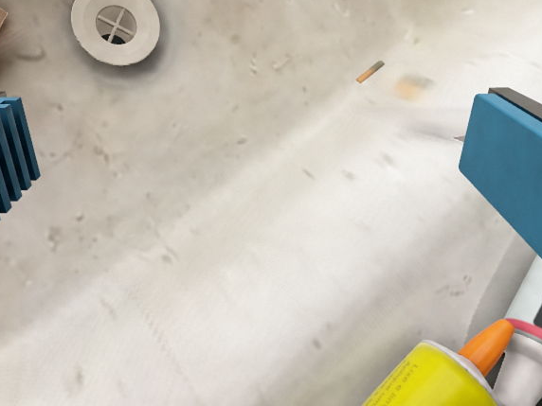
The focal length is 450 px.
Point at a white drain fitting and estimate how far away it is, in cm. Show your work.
Position in the image: (123, 4)
Edge pixels: (71, 22), (159, 22)
Size in pixels = 159 - 71 = 88 px
Actual size ≈ 5.1 cm
Depth = focal length * actual size / size in pixels = 450 * 5.1 / 88 = 26.1 cm
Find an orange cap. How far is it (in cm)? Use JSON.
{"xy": [495, 346], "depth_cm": 17.1}
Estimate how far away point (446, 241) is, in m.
0.20
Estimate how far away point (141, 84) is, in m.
0.28
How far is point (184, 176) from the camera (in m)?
0.28
